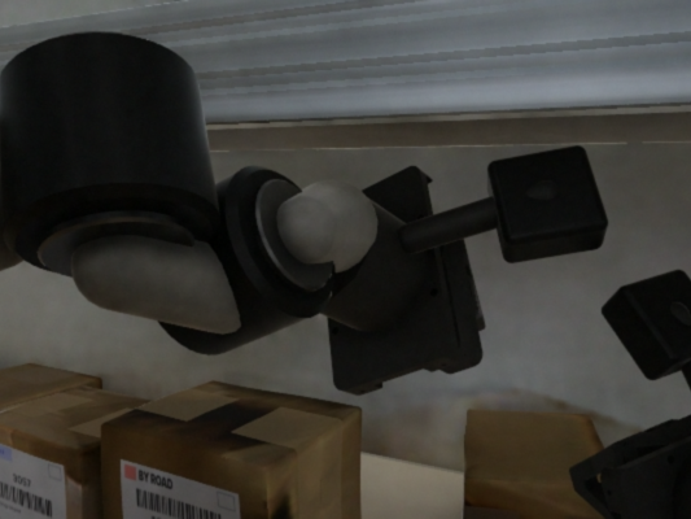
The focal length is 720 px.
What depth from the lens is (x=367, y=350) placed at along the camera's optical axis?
1.112ft

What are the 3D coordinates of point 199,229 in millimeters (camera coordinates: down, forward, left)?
(-10, 224, 46)

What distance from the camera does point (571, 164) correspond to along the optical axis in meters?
0.302

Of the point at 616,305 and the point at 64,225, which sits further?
the point at 616,305

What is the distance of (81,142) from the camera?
196mm

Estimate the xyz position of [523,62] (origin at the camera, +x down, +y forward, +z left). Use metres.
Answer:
(-0.062, 0.229, -0.056)

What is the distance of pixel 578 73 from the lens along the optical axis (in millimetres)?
220

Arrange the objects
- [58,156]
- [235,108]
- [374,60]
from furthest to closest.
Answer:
[235,108] → [374,60] → [58,156]

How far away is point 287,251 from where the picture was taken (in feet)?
0.793

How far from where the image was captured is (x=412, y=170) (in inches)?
14.14

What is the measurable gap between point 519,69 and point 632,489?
19.8 centimetres

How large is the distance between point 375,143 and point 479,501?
0.331m

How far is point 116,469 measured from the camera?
372mm

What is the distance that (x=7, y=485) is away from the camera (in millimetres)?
409

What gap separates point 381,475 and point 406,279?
0.414 metres

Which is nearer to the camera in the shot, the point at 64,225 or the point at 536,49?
the point at 64,225

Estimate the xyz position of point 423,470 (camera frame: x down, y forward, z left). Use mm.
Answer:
(204, 697, -75)

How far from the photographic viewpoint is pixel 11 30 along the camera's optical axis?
332 mm

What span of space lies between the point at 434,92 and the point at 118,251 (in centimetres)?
11.5

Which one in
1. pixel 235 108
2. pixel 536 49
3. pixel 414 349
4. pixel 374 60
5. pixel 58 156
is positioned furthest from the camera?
pixel 414 349

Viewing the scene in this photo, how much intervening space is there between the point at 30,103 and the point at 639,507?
292 mm

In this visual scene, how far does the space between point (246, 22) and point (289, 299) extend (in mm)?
111
